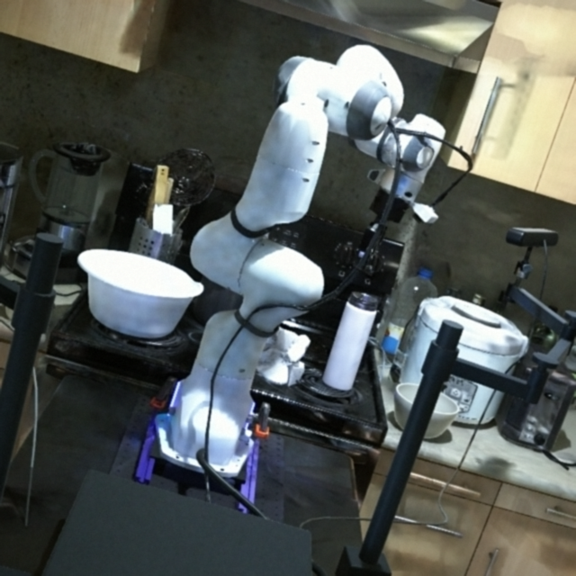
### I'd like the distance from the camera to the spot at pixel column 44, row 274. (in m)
1.16 m

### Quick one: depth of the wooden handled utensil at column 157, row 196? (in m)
2.39 m

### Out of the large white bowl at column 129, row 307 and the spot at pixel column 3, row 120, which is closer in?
the large white bowl at column 129, row 307

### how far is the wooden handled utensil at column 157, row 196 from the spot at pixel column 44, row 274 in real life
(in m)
1.25 m

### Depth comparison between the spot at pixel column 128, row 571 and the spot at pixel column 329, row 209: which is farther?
the spot at pixel column 329, row 209

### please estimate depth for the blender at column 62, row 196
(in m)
2.51 m

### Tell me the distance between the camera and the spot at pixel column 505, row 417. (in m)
2.45 m

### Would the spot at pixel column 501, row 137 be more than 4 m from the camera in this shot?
no

